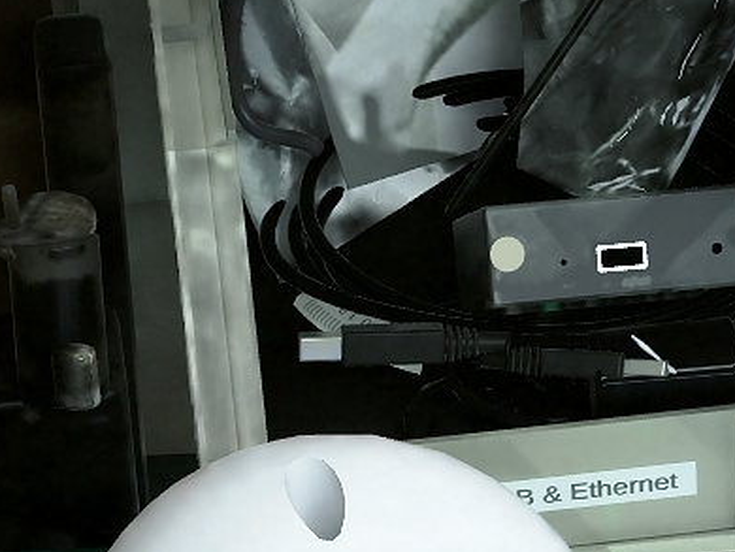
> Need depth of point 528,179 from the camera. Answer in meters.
I'd say 1.73 m.
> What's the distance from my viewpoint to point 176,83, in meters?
Close to 1.60 m.
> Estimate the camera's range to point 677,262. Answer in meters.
I'd say 1.63 m.
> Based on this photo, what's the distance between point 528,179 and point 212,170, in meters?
0.18 m or so.
